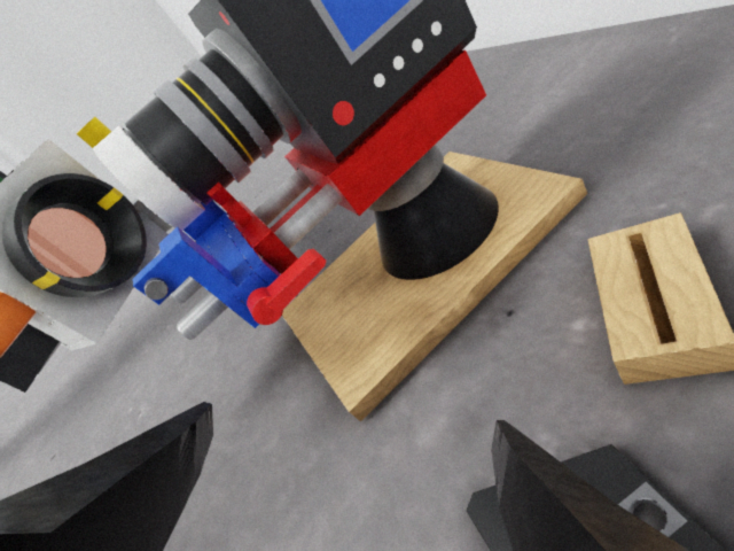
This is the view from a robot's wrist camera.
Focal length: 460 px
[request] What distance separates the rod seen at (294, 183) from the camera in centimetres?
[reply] 28.1 cm
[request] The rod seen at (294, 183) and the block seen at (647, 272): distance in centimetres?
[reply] 19.5 cm
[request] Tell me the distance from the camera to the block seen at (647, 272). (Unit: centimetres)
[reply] 21.3 cm
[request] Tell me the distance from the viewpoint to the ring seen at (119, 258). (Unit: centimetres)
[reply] 25.6 cm
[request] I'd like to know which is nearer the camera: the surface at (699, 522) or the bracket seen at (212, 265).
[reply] The surface at (699, 522)
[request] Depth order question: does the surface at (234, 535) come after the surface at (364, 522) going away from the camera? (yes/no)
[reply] Yes
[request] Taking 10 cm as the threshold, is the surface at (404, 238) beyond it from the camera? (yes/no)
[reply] Yes
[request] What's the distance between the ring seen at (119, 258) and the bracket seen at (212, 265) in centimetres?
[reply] 8.8 cm
